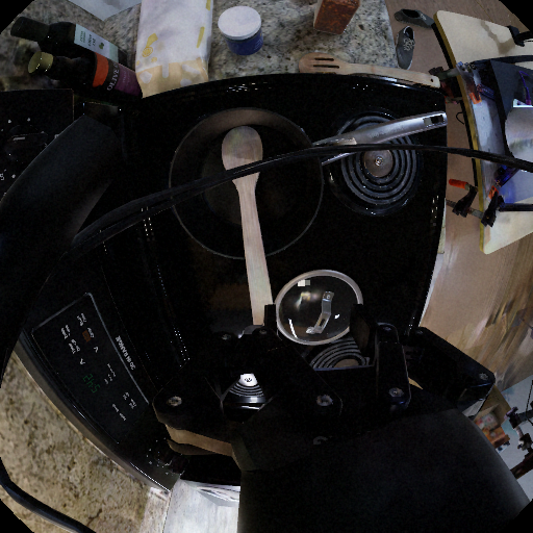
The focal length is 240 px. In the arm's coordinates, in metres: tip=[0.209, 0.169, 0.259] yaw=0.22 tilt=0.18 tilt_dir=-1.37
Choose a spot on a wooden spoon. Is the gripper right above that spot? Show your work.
Wooden spoon: pixel (254, 236)
Going straight down, the gripper lands at: (290, 224)
Offset right in the image ≈ -0.050 m
Offset up in the image ≈ 0.015 m, ignoring height (the point only appears below the landing spot because of the viewpoint)
Image right, in the arm's axes = (cos(yaw), sin(yaw)) = (cos(0.22), sin(0.22)) = (0.976, 0.218)
Image up, in the arm's axes = (-sin(yaw), cos(yaw)) = (-0.218, 0.976)
Move = offset right × image right + offset up × image up = -0.050 × (0.976, 0.218) + 0.015 × (-0.218, 0.976) = (-0.052, 0.004) m
New position = tip + move = (0.209, 0.169) + (-0.052, 0.004) = (0.157, 0.173) m
Length of the move = √((-0.052)² + 0.004²) = 0.052 m
Lined up (within 0.02 m)? 0.052 ≥ 0.02, so no
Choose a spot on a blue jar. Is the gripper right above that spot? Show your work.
Blue jar: pixel (257, 43)
Going straight down, the gripper lands at: (290, 224)
Offset right in the image ≈ -0.055 m
Offset up in the image ≈ 0.320 m
Image right, in the arm's axes = (cos(yaw), sin(yaw)) = (cos(0.22), sin(0.22)) = (0.976, 0.218)
Image up, in the arm's axes = (-sin(yaw), cos(yaw)) = (-0.218, 0.976)
Move = offset right × image right + offset up × image up = -0.055 × (0.976, 0.218) + 0.320 × (-0.218, 0.976) = (-0.123, 0.300) m
New position = tip + move = (0.209, 0.169) + (-0.123, 0.300) = (0.086, 0.469) m
Length of the move = √((-0.123)² + 0.300²) = 0.324 m
Lined up (within 0.02 m)? 0.324 ≥ 0.02, so no
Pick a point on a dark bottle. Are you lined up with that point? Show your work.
Dark bottle: pixel (107, 84)
Going straight down, the gripper lands at: (290, 224)
Offset right in the image ≈ -0.277 m
Offset up in the image ≈ 0.250 m
Image right, in the arm's axes = (cos(yaw), sin(yaw)) = (cos(0.22), sin(0.22)) = (0.976, 0.218)
Image up, in the arm's axes = (-sin(yaw), cos(yaw)) = (-0.218, 0.976)
Move = offset right × image right + offset up × image up = -0.277 × (0.976, 0.218) + 0.250 × (-0.218, 0.976) = (-0.325, 0.184) m
New position = tip + move = (0.209, 0.169) + (-0.325, 0.184) = (-0.116, 0.353) m
Length of the move = √((-0.325)² + 0.184²) = 0.373 m
Lined up (within 0.02 m)? 0.373 ≥ 0.02, so no
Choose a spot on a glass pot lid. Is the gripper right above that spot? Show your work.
Glass pot lid: pixel (315, 304)
Going straight down, the gripper lands at: (290, 224)
Offset right in the image ≈ 0.054 m
Offset up in the image ≈ -0.145 m
Image right, in the arm's axes = (cos(yaw), sin(yaw)) = (cos(0.22), sin(0.22)) = (0.976, 0.218)
Image up, in the arm's axes = (-sin(yaw), cos(yaw)) = (-0.218, 0.976)
Move = offset right × image right + offset up × image up = 0.054 × (0.976, 0.218) + (-0.145) × (-0.218, 0.976) = (0.084, -0.130) m
New position = tip + move = (0.209, 0.169) + (0.084, -0.130) = (0.293, 0.039) m
Length of the move = √(0.084² + (-0.130)²) = 0.155 m
Lined up (within 0.02 m)? 0.155 ≥ 0.02, so no
